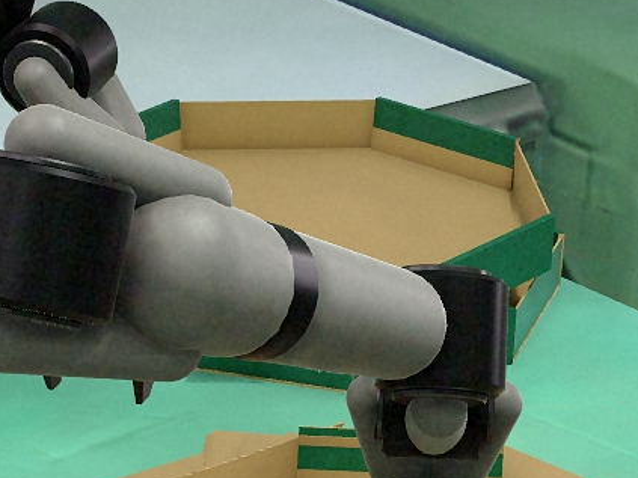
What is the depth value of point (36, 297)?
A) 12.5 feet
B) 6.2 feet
B
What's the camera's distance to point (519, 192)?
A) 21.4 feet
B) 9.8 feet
B
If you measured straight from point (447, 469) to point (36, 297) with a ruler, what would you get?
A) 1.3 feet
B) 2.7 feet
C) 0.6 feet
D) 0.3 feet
A
